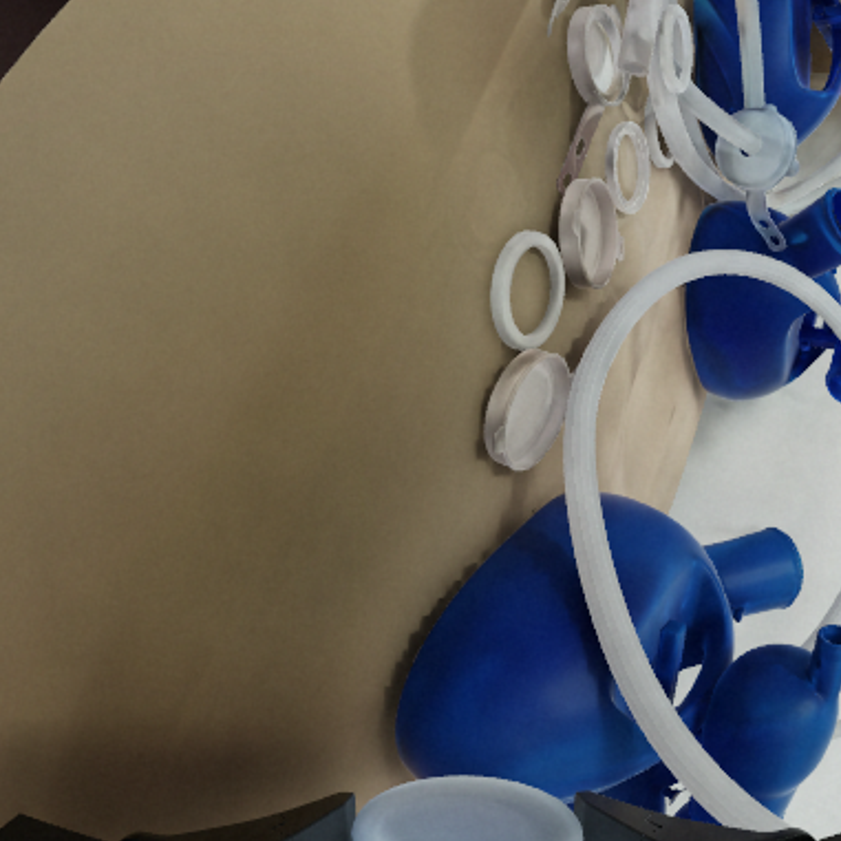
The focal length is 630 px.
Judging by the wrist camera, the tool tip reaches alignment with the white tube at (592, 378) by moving up.
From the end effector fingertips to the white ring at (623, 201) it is 33.7 centimetres.
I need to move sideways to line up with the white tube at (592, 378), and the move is 6.6 centimetres right.
